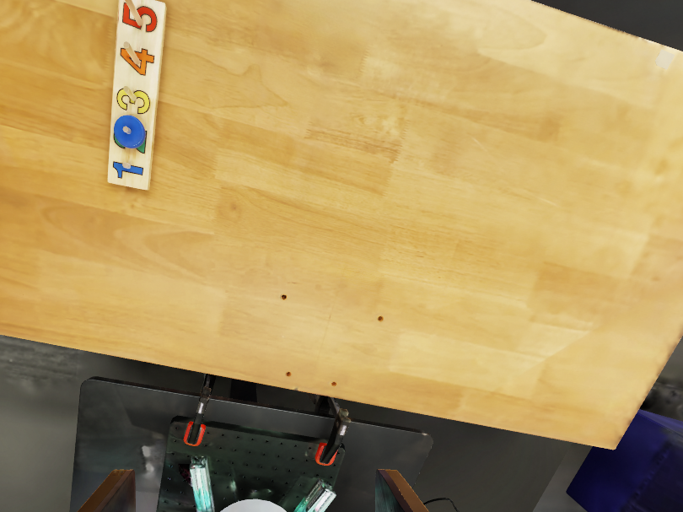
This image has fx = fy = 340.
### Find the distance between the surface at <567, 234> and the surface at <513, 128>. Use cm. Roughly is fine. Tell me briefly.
It's about 18 cm.

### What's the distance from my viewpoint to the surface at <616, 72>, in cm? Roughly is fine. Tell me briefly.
It's 60 cm away.

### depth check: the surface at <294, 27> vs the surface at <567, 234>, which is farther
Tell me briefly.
The farther one is the surface at <567, 234>.

